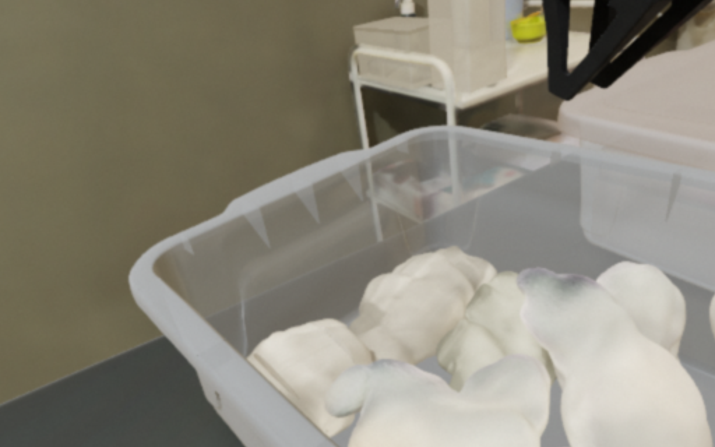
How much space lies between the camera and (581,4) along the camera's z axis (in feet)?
4.152

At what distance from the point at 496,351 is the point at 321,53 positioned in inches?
40.19

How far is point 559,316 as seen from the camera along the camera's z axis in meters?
0.271

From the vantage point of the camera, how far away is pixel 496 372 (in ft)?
0.860

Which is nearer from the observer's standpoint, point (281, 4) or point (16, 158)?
point (16, 158)

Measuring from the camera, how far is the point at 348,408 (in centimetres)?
25.0

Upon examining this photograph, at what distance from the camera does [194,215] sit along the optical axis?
1.202 meters

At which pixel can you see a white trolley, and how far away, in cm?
(520, 66), 113.9 cm

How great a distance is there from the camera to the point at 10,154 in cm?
97.4

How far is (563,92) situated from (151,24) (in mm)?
921

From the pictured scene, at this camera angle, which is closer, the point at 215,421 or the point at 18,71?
the point at 215,421

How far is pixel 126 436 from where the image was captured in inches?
13.98

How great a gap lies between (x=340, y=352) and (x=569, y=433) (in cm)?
13.1

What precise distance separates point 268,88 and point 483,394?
104.3 cm

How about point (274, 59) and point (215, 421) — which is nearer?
point (215, 421)

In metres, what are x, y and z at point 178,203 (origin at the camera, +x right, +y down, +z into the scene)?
(-0.389, -0.044, 1.172)

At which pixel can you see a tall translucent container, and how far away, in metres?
[457,21], 0.983 metres

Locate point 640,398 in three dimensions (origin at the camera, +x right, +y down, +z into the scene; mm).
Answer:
(111, 69, 221)

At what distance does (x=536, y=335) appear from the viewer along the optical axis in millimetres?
275
